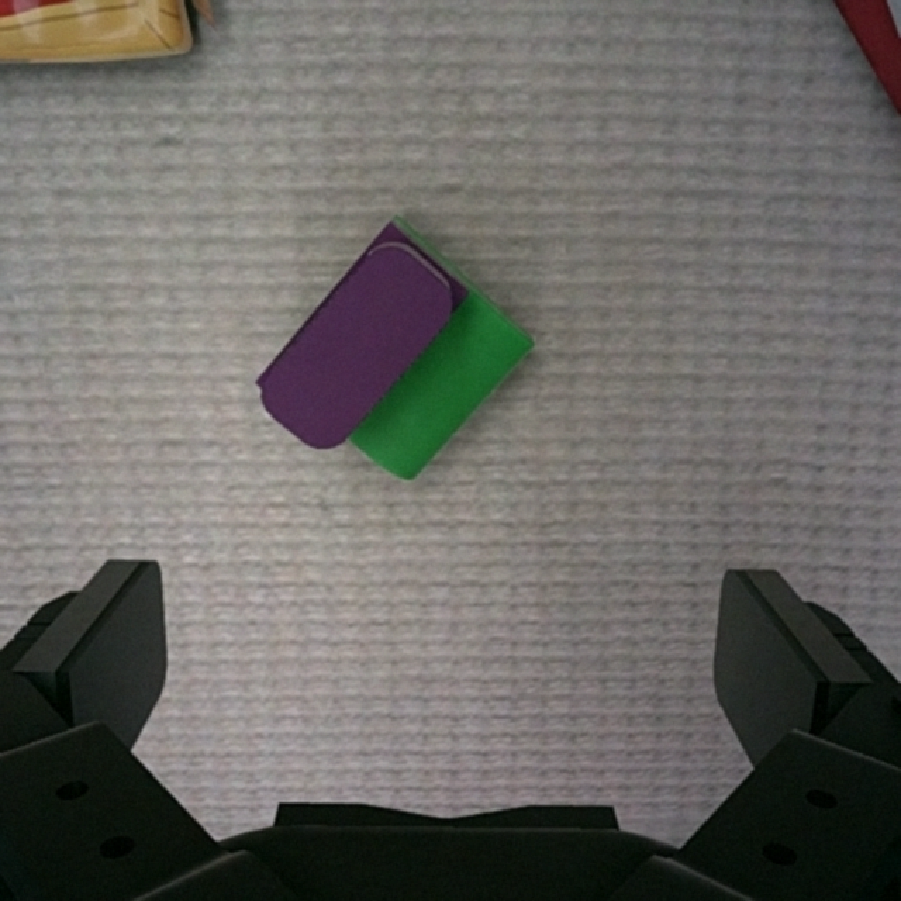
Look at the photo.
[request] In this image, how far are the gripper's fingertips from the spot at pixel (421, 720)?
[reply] 24.2 cm
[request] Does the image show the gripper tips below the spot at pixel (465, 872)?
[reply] no
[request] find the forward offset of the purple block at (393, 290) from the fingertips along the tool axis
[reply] 12.2 cm
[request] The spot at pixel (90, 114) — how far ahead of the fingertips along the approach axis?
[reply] 19.9 cm
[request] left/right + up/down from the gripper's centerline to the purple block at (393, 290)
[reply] 1.3 cm left, 3.7 cm up
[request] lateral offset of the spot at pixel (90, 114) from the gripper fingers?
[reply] 11.6 cm left
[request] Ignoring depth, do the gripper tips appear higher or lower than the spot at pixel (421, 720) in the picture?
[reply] higher
